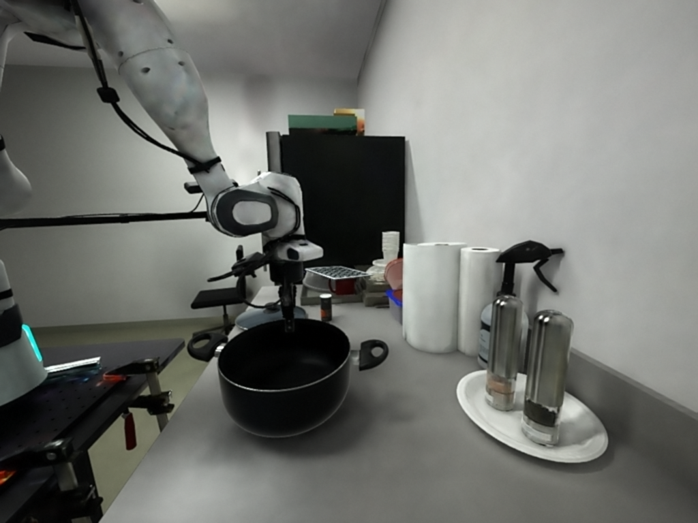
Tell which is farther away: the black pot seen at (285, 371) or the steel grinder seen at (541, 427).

the black pot

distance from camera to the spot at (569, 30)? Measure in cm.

52.5 cm

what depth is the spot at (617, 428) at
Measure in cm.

45.0 cm

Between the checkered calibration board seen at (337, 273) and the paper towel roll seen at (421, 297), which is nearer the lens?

the paper towel roll

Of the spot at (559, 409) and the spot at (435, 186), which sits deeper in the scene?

the spot at (435, 186)

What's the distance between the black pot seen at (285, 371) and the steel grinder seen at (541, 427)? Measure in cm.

48.2 cm

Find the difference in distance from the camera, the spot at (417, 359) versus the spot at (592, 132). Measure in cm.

20.5 cm

